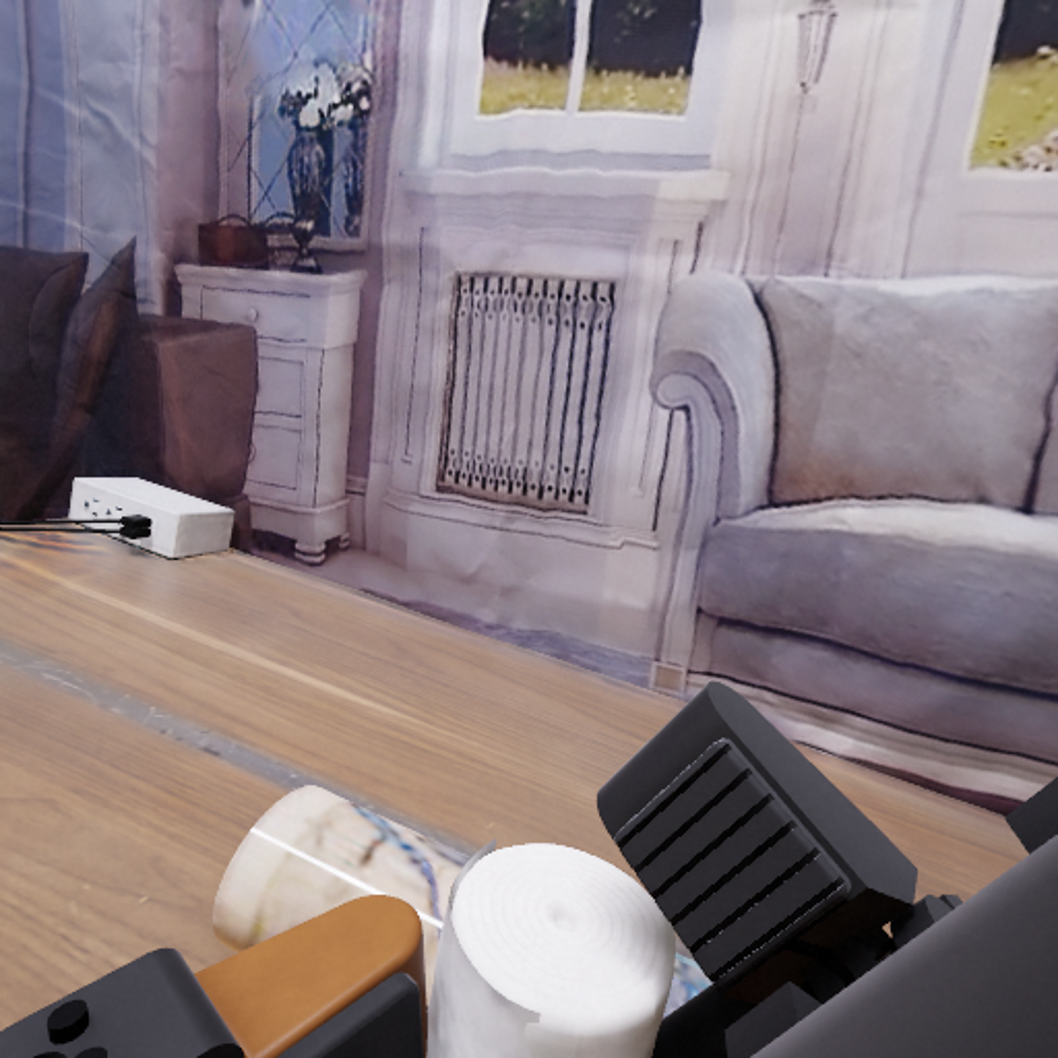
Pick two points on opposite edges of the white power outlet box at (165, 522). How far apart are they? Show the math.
Physical size ≈ 15.5 cm
Endpoints: (72, 492), (229, 544)
Size in pixels = √((229 - 72)² + (544 - 492)²) = 165 px
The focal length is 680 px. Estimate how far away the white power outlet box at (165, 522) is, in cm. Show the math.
Depth = focal length × physical size / size in pixels = 680 × 15.5 / 165 = 63.9 cm
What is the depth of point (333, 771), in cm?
37.1
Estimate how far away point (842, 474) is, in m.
0.505
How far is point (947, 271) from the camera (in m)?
0.461
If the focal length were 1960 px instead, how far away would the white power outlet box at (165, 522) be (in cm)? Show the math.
Depth = focal length × physical size / size in pixels = 1960 × 15.5 / 165 = 184.1 cm
